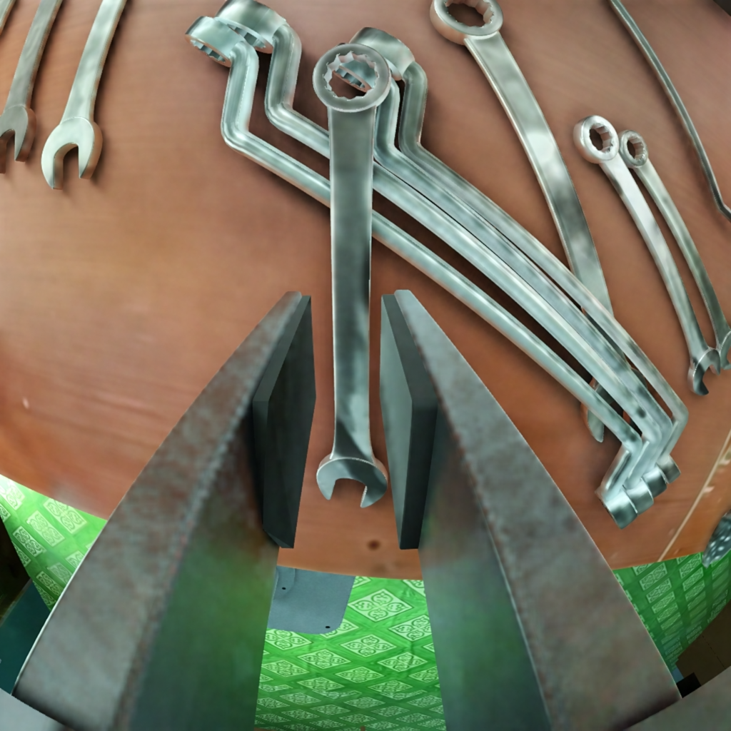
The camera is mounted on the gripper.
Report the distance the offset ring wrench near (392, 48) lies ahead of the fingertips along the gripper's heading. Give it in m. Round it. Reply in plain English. The forward offset of the offset ring wrench near (392, 48) from the gripper's fingertips along the tool axis is 0.02 m.
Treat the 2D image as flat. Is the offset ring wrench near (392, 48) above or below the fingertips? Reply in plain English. The offset ring wrench near (392, 48) appears above the fingertips in the 2D image.
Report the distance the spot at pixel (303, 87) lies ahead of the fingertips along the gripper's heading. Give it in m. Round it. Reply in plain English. The forward offset of the spot at pixel (303, 87) from the gripper's fingertips along the tool axis is 0.04 m.
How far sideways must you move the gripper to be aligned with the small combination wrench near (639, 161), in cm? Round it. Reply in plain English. Taken left-right from the claw, the small combination wrench near (639, 161) is located 11 cm right.
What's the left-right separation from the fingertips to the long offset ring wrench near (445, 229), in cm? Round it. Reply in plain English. Laterally, the long offset ring wrench near (445, 229) lies away from the gripper tips by 3 cm right.
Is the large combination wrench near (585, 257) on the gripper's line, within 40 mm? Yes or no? no
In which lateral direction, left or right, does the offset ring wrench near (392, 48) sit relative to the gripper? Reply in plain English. For alignment with the offset ring wrench near (392, 48), the direction of travel is right.
